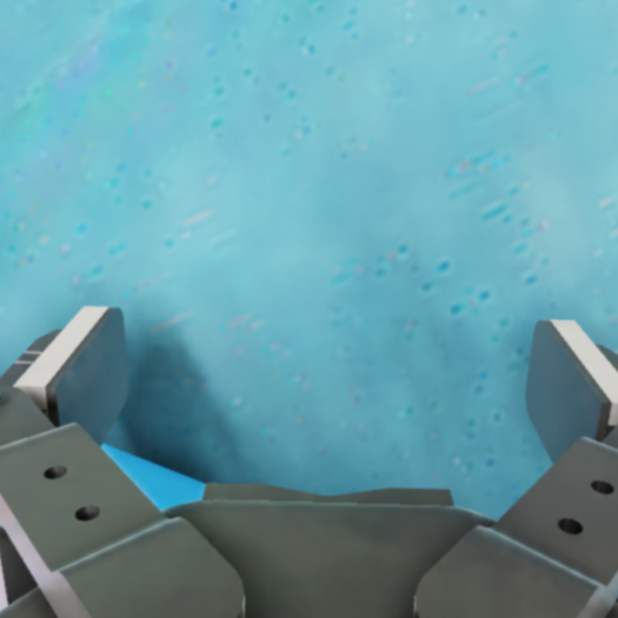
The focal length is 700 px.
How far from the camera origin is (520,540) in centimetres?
7.1

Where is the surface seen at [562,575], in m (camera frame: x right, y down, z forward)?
(0.023, 0.024, 0.063)

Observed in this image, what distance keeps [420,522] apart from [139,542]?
3.3cm

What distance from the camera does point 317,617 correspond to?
6.9 cm

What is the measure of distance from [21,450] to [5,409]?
0.83 inches

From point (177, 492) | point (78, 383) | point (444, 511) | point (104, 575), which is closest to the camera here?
point (104, 575)

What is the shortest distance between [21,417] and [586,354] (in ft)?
0.31

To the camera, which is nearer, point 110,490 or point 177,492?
point 110,490

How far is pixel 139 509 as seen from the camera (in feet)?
0.24

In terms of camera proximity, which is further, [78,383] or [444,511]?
[78,383]

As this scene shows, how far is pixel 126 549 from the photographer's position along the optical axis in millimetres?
66

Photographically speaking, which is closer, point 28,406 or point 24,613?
point 24,613

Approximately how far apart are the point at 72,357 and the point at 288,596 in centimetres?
6.6

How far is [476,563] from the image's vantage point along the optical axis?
64mm

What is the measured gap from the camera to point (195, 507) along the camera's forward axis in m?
0.09

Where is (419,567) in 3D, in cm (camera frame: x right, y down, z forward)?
(1.2, 2.8, 7.6)

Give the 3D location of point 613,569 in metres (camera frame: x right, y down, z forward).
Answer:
(0.029, 0.025, 0.067)

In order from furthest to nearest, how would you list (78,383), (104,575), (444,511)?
(78,383), (444,511), (104,575)

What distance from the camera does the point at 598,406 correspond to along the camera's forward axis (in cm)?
11.1

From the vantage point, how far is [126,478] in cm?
8.0

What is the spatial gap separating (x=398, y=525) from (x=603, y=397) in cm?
4.8

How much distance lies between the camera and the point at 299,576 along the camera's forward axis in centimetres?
7.4
